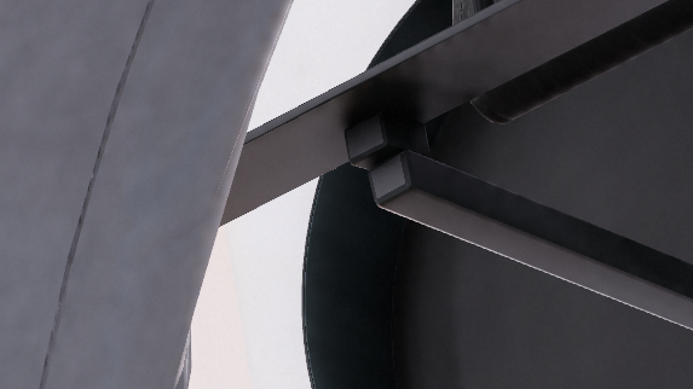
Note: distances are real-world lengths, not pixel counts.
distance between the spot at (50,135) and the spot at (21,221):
0.011 metres
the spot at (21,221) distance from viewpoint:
0.537 metres
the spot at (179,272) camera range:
0.555 metres
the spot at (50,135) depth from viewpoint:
0.534 metres
